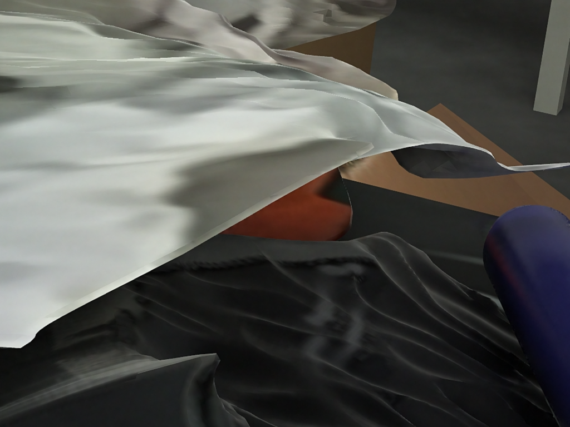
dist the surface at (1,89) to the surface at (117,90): 0.03 meters.
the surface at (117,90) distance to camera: 0.50 meters.
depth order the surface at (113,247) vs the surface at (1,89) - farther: The surface at (1,89).
